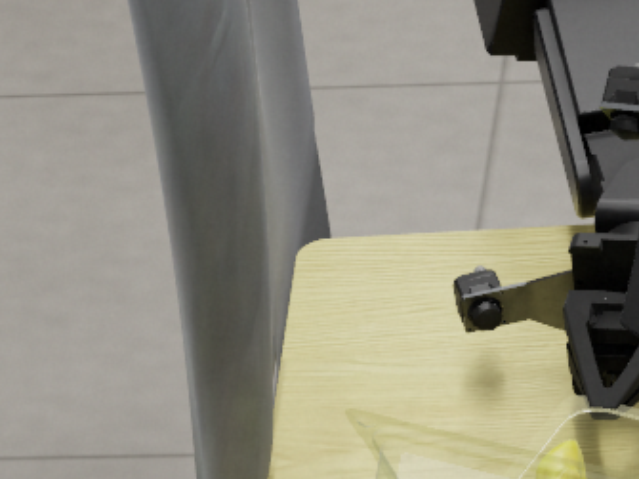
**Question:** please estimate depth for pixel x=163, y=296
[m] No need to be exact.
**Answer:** 3.9 m

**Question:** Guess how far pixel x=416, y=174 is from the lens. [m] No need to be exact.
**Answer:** 4.0 m

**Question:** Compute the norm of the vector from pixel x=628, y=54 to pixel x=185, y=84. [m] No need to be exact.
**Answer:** 0.6 m

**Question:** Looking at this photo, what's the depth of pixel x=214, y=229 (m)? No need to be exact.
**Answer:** 2.1 m

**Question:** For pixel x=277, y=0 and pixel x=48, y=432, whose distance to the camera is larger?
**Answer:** Pixel x=48, y=432

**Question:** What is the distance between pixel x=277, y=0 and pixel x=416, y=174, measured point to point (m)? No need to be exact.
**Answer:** 1.4 m

